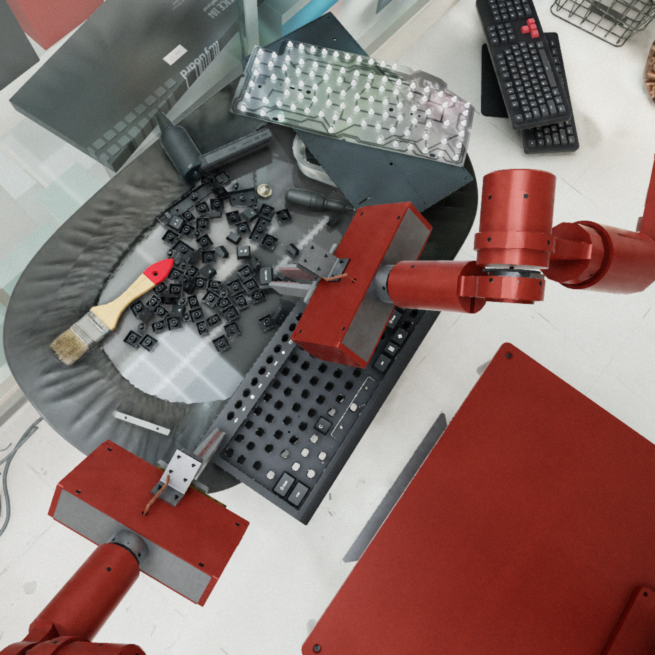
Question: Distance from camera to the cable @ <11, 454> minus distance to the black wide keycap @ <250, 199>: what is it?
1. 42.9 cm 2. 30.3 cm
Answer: 2. 30.3 cm

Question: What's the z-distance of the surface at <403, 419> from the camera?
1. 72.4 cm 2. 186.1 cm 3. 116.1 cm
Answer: 3. 116.1 cm

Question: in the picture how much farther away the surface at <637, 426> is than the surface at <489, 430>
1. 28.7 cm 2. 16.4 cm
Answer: 1. 28.7 cm

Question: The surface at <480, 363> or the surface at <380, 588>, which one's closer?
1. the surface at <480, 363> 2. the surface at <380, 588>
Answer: 2. the surface at <380, 588>

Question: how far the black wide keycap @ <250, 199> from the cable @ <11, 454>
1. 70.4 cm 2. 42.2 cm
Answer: 1. 70.4 cm

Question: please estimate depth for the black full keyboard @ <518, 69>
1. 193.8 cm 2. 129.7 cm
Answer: 2. 129.7 cm

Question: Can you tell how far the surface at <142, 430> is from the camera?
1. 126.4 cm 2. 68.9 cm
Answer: 2. 68.9 cm

